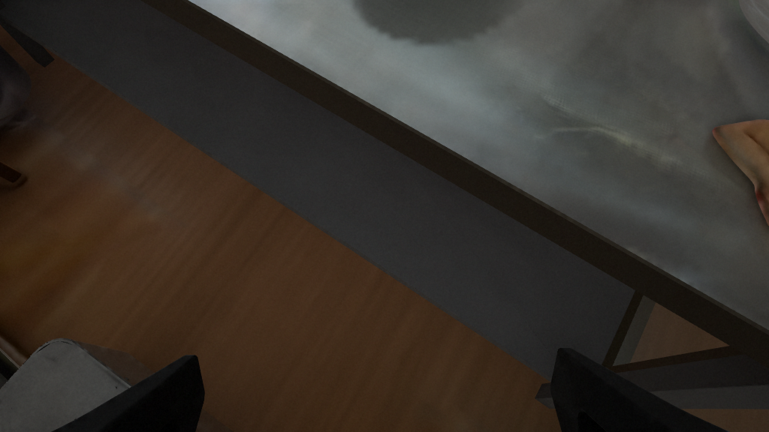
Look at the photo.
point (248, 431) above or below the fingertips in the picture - Below.
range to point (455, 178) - 37.4 cm.
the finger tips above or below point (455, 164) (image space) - Below.
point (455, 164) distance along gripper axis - 25.6 cm.
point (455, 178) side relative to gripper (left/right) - Right.
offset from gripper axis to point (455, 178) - 6.6 cm to the right, 4.0 cm down.
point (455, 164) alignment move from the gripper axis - 6.3 cm to the right, 2.4 cm down.
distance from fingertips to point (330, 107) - 32.7 cm.
